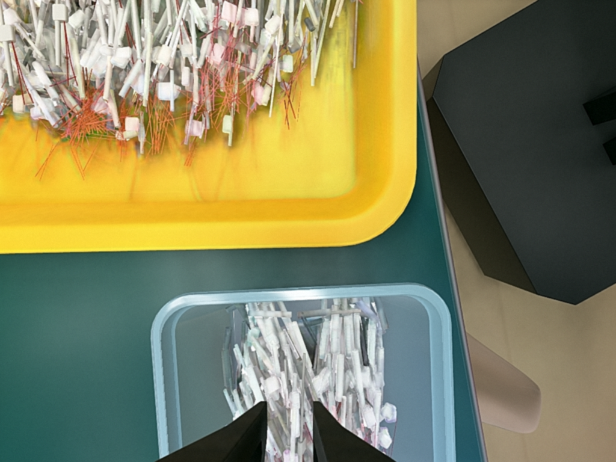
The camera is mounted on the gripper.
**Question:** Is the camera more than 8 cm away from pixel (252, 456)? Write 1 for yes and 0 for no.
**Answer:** 1

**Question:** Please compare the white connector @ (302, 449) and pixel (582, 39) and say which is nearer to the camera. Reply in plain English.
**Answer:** The nearer one is the white connector @ (302, 449).

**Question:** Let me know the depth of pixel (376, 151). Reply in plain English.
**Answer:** Around 15.8 cm.

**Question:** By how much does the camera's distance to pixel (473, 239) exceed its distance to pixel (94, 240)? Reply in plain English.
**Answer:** My estimate is 68.8 cm.

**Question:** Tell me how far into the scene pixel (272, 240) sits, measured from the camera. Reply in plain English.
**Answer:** Pixel (272, 240) sits about 14.9 cm away.

